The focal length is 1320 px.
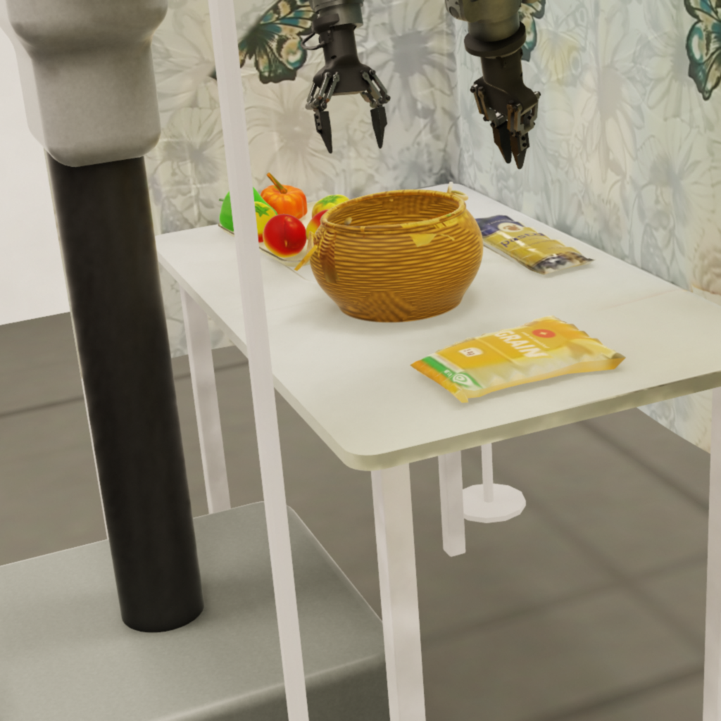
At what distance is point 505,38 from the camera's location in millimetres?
1592

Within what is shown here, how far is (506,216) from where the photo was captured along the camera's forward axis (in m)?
2.193

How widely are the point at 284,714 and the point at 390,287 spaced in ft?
2.061

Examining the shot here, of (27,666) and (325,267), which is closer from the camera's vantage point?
(325,267)

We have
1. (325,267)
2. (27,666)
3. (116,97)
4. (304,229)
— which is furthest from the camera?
(304,229)

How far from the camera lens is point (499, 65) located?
1616 mm

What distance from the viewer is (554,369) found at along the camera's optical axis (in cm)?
158.8

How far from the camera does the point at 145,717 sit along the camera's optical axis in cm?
182.6

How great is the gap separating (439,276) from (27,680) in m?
0.841

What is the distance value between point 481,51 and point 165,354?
0.640 meters

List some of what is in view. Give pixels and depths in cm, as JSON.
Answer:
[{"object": "brown wicker basket", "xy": [410, 269], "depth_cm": 176.0}, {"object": "orange food packet", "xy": [466, 358], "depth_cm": 160.3}, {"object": "pasta packet", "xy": [537, 246], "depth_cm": 202.2}, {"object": "tomato", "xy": [291, 242], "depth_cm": 210.1}]

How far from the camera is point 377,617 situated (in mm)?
2026

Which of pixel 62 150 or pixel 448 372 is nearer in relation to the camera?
pixel 448 372

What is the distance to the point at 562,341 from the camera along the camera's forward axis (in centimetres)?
163.4

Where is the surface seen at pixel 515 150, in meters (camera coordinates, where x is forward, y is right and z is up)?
(1.707, 0.199, 0.271)

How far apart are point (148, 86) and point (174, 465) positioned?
564 mm

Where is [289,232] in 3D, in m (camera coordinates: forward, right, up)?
(2.101, -0.112, 0.204)

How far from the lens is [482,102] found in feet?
5.540
